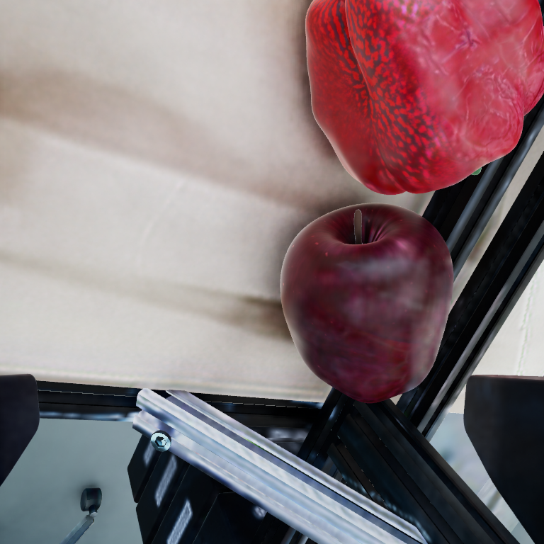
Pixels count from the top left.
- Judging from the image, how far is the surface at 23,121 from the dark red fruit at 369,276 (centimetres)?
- 12.4 centimetres
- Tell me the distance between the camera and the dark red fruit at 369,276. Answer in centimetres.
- 17.6 centimetres
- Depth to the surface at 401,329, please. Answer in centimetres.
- 18.2 centimetres
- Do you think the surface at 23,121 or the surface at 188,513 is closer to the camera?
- The surface at 23,121
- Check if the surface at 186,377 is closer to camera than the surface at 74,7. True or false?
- False
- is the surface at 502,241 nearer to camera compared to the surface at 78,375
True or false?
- False
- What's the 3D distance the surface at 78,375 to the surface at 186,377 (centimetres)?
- 4.8 centimetres
